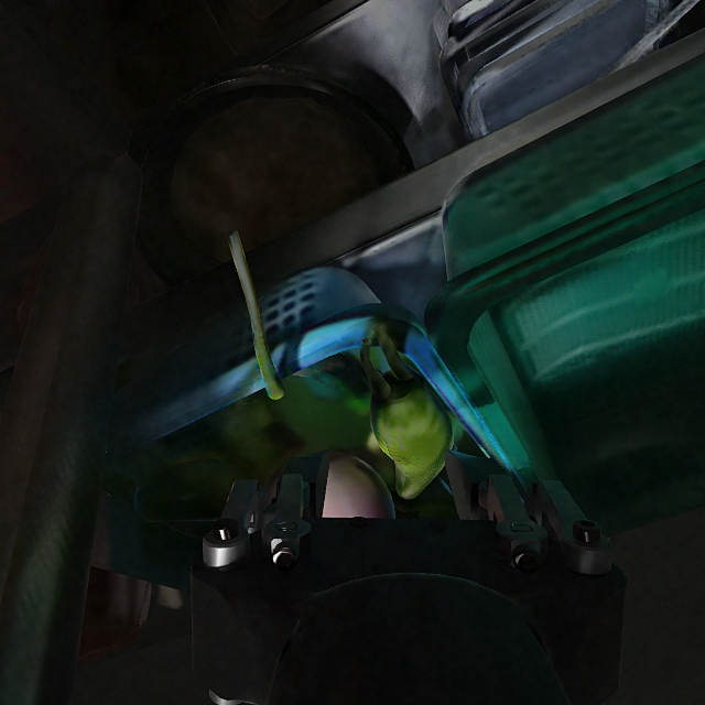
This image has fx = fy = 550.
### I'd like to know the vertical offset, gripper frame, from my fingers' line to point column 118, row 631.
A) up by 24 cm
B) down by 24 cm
B

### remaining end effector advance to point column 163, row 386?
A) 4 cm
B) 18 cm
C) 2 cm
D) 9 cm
A

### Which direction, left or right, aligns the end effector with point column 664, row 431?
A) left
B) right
B

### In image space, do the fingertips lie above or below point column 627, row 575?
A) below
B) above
B

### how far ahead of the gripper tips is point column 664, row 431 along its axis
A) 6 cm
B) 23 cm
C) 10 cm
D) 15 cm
B

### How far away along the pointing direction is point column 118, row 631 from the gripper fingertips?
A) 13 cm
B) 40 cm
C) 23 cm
C

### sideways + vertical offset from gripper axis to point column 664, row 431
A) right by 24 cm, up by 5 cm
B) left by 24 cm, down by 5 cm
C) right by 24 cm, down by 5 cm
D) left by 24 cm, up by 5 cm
C

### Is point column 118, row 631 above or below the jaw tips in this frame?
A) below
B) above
A

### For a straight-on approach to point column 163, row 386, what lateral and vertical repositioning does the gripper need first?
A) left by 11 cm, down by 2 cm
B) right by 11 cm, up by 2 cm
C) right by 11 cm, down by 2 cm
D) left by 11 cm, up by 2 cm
D

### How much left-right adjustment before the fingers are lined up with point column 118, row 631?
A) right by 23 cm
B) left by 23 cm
B

